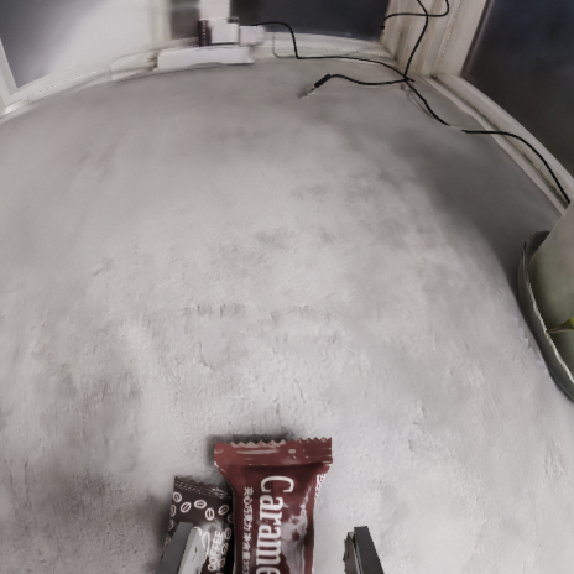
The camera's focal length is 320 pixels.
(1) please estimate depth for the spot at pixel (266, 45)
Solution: Looks like 41.4 cm.
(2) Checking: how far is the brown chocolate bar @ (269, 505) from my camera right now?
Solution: I'd say 8.8 cm.
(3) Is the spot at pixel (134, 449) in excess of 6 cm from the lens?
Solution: yes
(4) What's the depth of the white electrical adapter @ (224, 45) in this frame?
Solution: Somewhere near 34.8 cm.
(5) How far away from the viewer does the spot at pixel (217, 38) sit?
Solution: Depth: 33.8 cm.
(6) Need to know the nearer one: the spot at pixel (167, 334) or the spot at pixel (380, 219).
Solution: Going with the spot at pixel (167, 334).
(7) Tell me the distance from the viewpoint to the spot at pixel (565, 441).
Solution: Around 11.7 cm.
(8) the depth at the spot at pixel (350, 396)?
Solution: It's roughly 13.2 cm from the lens.
